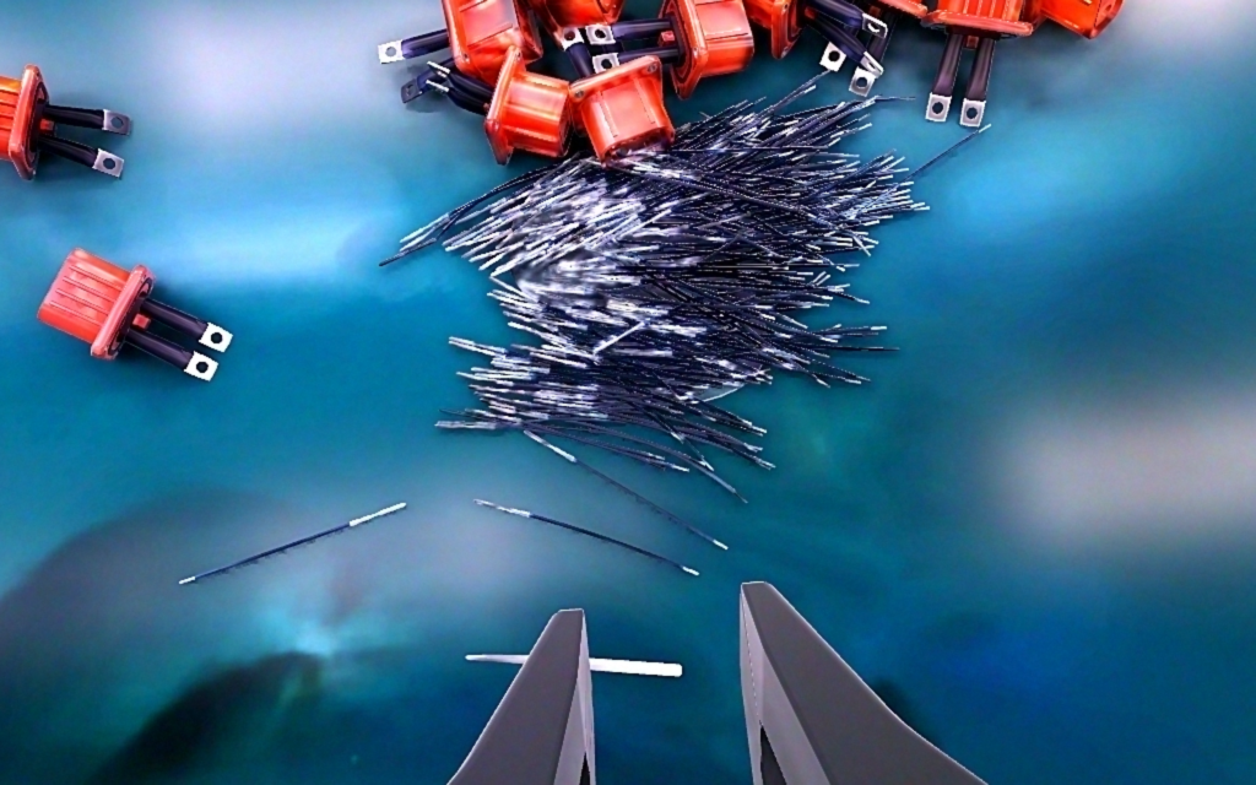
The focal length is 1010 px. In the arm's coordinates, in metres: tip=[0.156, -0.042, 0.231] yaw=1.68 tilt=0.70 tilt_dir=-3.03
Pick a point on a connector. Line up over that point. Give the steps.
Connector: at (71, 306)
Going straight down, the gripper lands at: (651, 587)
Error right in the picture ~ -0.217 m
Error up in the picture ~ 0.122 m
Picture right, in the arm's axes = (cos(yaw), sin(yaw)) = (cos(1.68), sin(1.68)) = (-0.109, 0.994)
Picture up, in the arm's axes = (-sin(yaw), cos(yaw)) = (-0.994, -0.109)
Move = error right * picture right + error up * picture up = -0.217 * (-0.109, 0.994) + 0.122 * (-0.994, -0.109) = (-0.098, -0.229) m
Target = tip + move = (0.156, -0.042) + (-0.098, -0.229) = (0.058, -0.271) m
Distance to move = sqrt((-0.098)**2 + (-0.229)**2) = 0.249 m
Lined up before the move (within 0.02 m)? 0.249 >= 0.02, so no
